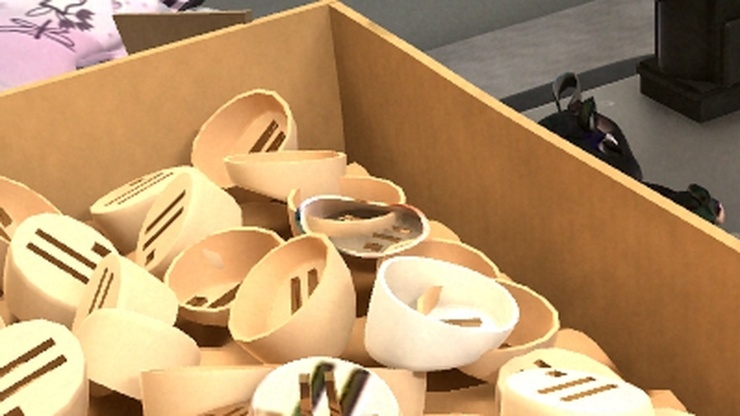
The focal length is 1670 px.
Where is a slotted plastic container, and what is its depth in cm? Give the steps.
Location: (472, 298)
Opposite edges: (369, 305), (509, 333)
Span in the image = √((509 − 369)² + (333 − 305)²) = 143 px
True span ≈ 5.6 cm
Distance from the camera = focal length × true span ÷ span in the image = 1670 × 5.6 ÷ 143 = 65.4 cm
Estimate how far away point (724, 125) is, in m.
1.028
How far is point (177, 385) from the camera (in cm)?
61.1
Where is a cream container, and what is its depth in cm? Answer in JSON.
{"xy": [282, 403], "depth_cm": 60.7}
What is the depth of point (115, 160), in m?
0.849
